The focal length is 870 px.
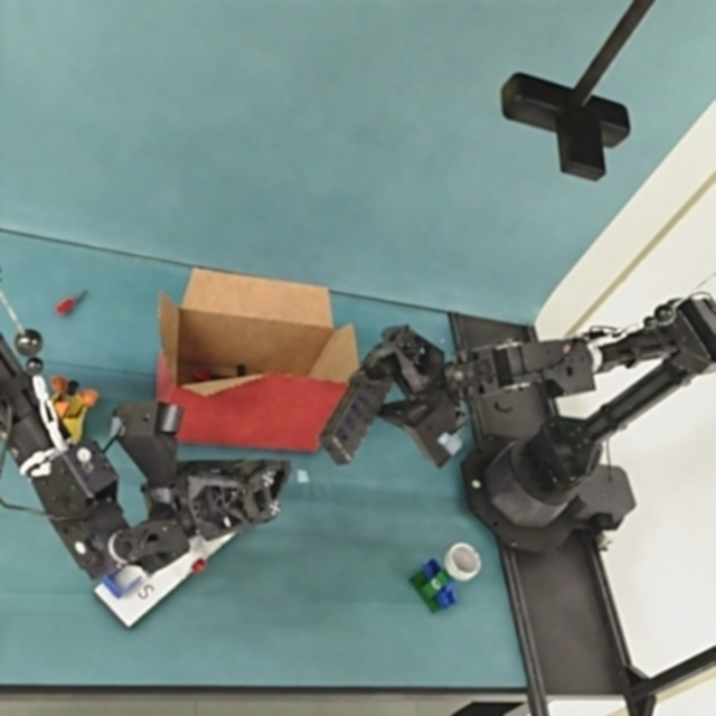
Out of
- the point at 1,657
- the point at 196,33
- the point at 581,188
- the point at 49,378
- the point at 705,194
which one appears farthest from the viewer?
the point at 705,194

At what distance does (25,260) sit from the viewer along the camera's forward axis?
1.339 m

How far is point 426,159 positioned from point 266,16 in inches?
13.61

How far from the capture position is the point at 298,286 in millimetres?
1302

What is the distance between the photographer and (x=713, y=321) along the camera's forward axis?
3.633ft

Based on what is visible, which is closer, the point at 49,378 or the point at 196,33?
the point at 196,33

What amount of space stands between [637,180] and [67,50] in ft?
2.958

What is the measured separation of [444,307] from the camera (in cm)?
162.6

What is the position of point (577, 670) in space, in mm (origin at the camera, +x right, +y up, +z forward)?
(326, -464, 1293)

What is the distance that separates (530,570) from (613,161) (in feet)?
2.182

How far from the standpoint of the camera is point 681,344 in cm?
106.2

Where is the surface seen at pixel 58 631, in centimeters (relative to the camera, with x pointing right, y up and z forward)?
(-35.7, -32.6, 103.8)

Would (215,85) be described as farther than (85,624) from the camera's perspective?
Yes

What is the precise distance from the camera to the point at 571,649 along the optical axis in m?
1.310

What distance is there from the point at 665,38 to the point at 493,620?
868mm

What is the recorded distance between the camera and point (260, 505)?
83.3cm

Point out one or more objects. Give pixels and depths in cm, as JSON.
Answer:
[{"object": "box", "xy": [262, 336], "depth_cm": 130.8}, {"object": "toy", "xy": [431, 577], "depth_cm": 124.4}, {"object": "black usb hub", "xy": [349, 415], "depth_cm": 105.8}, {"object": "rotor", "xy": [88, 401], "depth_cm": 113.2}]

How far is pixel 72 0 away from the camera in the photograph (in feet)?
3.560
